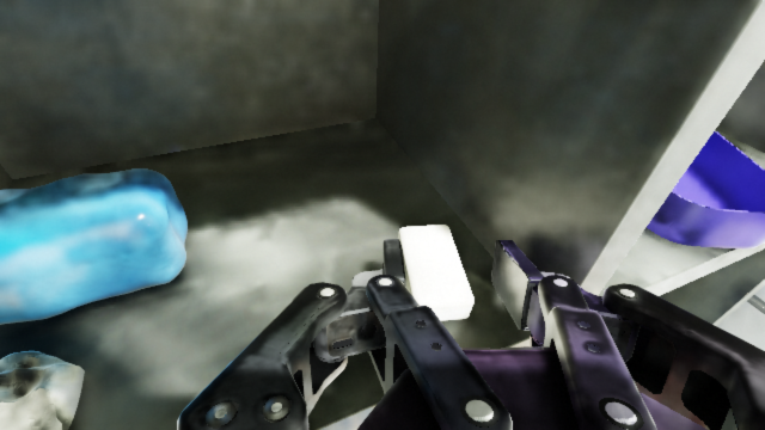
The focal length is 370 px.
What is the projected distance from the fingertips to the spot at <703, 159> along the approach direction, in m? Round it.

About 0.09 m

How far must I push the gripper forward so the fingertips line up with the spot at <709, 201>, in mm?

About 61 mm

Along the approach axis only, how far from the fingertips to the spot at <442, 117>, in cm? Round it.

About 5 cm

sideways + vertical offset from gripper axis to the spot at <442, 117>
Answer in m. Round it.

0.01 m to the right, 0.06 m up

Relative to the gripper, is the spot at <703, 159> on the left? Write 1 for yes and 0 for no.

0

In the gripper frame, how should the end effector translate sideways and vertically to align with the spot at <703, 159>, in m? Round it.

0.19 m to the right, 0.03 m up

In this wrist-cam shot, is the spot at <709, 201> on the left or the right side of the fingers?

Right

